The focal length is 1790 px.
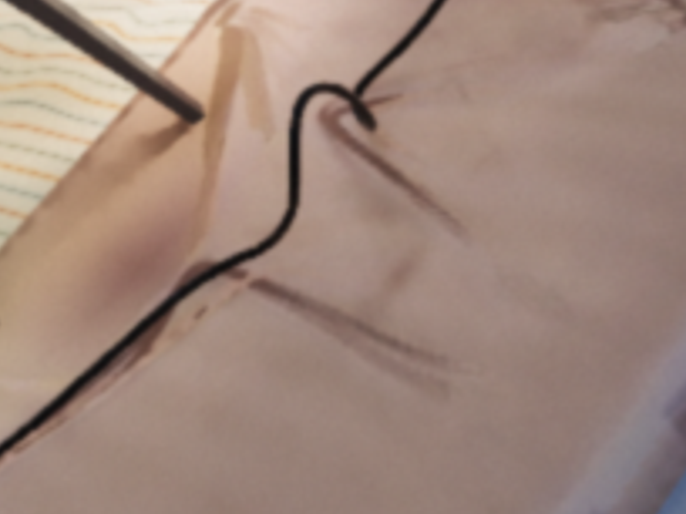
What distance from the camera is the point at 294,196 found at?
0.49 meters

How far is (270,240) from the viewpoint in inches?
20.10

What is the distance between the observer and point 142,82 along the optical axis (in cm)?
58.9

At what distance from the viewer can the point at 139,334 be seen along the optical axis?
1.700 feet

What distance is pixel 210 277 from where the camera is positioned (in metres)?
0.52

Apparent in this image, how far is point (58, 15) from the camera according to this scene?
1.872 ft

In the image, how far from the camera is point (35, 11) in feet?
1.86

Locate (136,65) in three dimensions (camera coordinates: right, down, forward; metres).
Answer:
(-0.068, -0.063, 0.588)

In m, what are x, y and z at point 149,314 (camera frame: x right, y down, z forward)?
(-0.056, 0.017, 0.520)

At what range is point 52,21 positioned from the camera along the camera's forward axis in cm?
57.0

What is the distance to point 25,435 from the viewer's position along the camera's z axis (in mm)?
510
